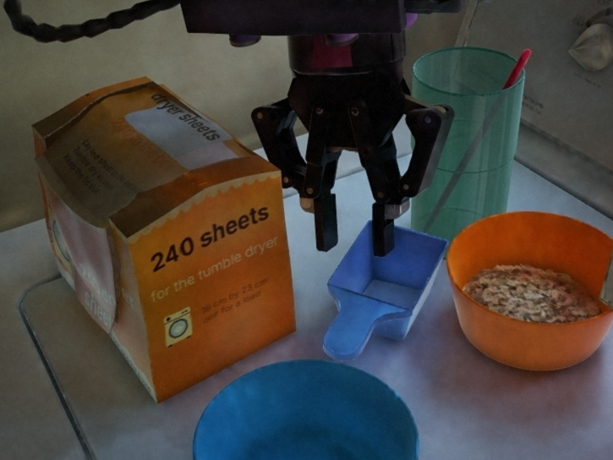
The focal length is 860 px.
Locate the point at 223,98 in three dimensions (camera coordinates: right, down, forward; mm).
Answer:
(-80, -127, 833)

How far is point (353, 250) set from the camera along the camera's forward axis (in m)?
0.598

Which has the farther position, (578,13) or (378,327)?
(578,13)

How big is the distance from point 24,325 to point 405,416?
30.0 cm

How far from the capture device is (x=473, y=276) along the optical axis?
2.008ft

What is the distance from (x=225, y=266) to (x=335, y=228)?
109 millimetres

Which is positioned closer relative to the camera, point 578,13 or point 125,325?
point 125,325

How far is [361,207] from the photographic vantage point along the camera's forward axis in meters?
0.714

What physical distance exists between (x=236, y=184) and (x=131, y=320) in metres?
0.108

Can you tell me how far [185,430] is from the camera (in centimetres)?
52.6

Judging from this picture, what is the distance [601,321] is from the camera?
1.715 feet

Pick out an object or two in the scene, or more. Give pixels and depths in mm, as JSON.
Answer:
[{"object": "washer knob", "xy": [590, 57], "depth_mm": 722}, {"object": "orange box", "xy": [146, 187], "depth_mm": 519}, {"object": "blue scoop", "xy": [346, 336], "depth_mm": 532}, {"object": "orange bowl", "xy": [469, 255], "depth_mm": 604}]

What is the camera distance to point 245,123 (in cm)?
86.2

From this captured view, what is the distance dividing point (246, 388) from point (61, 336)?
6.88 inches

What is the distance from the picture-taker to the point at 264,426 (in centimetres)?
50.8

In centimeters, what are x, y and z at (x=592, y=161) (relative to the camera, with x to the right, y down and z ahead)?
(24.5, -5.9, 73.8)

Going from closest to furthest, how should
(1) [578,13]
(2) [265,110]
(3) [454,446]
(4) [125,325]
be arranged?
(3) [454,446]
(4) [125,325]
(2) [265,110]
(1) [578,13]

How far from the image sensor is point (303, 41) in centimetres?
53.0
